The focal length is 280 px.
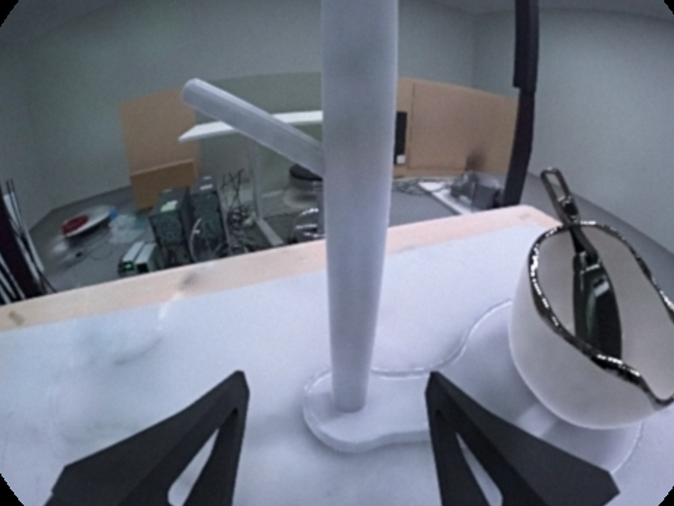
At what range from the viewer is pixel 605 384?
0.207 feet

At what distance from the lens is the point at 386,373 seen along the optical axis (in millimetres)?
155

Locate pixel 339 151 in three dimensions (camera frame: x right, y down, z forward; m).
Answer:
(0.000, -0.025, 0.066)

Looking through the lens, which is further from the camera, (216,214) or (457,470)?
(216,214)

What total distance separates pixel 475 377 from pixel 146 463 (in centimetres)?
17.1

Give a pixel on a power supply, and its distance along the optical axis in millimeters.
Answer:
(128,266), 1307 millimeters

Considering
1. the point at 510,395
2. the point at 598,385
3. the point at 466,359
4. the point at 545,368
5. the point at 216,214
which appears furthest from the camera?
the point at 216,214

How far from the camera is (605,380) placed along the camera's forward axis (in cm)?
6.3

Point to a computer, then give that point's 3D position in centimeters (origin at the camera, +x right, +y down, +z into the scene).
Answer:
(205, 205), at (-65.8, -23.4, 129.1)

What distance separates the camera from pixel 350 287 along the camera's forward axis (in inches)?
3.43

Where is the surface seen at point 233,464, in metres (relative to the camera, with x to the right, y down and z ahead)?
(-0.037, 0.075, 0.075)

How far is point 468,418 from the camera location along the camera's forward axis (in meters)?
0.062

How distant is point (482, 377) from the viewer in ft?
0.483

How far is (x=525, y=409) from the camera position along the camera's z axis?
0.401 feet

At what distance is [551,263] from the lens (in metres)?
0.158

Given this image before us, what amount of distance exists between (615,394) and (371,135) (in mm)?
129

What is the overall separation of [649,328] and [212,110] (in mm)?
272

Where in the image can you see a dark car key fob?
(591, 309)

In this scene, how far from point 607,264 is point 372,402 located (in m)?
0.199

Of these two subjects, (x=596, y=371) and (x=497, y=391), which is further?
(x=497, y=391)
